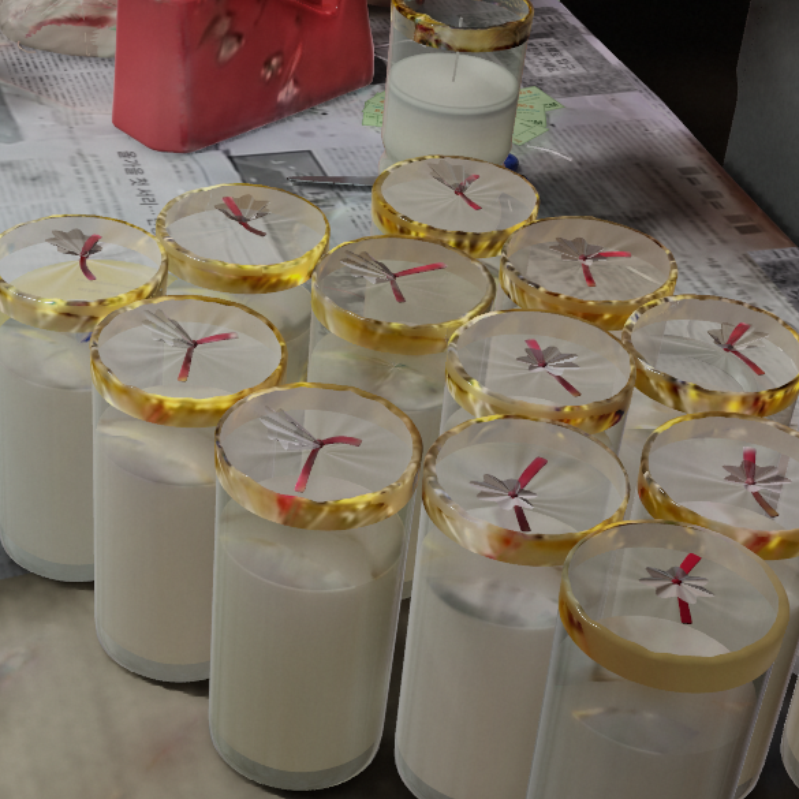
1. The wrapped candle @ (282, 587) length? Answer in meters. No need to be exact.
0.17
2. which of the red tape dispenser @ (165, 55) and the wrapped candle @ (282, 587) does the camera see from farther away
red tape dispenser
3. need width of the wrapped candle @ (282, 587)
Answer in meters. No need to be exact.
0.07
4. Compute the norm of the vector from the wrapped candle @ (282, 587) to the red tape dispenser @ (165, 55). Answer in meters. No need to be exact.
0.58
